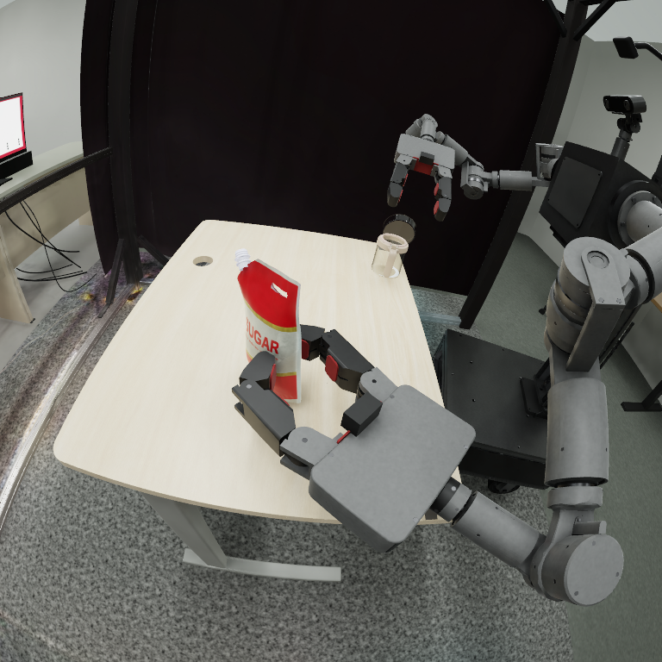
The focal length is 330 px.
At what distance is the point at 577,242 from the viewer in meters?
0.26

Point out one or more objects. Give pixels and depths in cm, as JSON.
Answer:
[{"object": "clear glass jar", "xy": [391, 255], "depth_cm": 74.9}]

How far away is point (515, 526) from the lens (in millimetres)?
259

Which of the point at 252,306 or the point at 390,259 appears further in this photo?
the point at 390,259

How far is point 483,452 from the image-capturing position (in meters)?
0.89

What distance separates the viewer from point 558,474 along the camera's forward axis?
0.25m

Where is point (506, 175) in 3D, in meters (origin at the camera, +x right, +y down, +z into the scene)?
(0.630, -0.559, 0.992)

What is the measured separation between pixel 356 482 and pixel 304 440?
6.9 centimetres

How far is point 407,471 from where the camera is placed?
308 mm

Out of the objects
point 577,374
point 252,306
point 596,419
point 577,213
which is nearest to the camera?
point 596,419

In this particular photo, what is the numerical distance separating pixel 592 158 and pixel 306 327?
0.75 m

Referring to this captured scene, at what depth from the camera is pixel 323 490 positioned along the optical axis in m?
0.29

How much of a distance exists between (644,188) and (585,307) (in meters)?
0.48

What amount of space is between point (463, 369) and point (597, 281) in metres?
0.92

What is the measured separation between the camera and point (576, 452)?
0.24m

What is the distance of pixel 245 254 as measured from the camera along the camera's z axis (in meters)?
0.42

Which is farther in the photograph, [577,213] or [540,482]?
[540,482]

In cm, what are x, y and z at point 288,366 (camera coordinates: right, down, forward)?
(-5.5, 4.6, 42.8)
